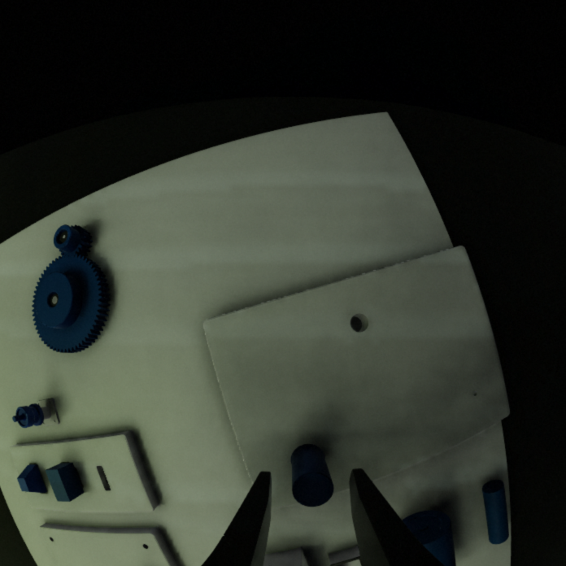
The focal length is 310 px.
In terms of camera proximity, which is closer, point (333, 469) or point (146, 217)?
point (333, 469)

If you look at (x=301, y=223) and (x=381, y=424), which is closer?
(x=381, y=424)

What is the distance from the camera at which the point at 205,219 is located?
17.5 centimetres

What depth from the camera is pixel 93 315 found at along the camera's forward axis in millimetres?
155

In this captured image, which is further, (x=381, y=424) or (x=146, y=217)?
(x=146, y=217)

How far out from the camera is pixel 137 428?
0.15 meters

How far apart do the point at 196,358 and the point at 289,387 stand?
54 millimetres

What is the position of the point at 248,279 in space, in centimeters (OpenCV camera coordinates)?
(-1.9, -0.2, 16.7)

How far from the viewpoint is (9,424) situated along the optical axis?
0.491 feet

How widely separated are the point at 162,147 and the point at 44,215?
11.0 cm

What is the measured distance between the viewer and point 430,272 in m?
0.15

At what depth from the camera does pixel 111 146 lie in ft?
0.65

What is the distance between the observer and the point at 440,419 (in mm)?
136

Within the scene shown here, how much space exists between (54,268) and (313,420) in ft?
0.59

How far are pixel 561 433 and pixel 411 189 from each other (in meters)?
0.22

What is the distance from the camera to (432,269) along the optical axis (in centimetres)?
15.2

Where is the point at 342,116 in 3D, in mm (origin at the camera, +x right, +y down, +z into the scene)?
(42, -120, 197)
